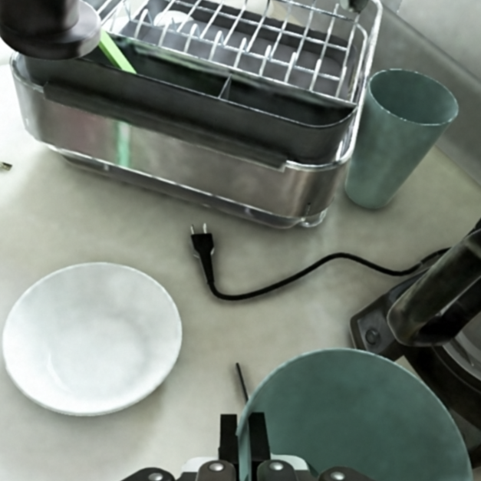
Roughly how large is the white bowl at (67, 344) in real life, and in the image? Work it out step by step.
Physical size ~ 13.5 cm
Edges: (2, 339), (181, 339)
Apparent size = 181 - 2 = 179 px
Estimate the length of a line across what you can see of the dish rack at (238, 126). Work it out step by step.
Physical size ~ 35.0 cm
Edges: (17, 99), (363, 99)
Apparent size = 363 - 17 = 346 px
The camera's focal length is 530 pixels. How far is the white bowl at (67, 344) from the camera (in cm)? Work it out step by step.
Distance = focal length * physical size / apparent size = 530 * 13.5 / 179 = 40.0 cm
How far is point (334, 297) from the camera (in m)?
0.517
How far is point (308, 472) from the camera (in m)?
0.173
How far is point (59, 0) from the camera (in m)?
0.182
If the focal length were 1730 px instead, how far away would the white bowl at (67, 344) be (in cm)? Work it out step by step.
Distance = focal length * physical size / apparent size = 1730 * 13.5 / 179 = 130.5 cm
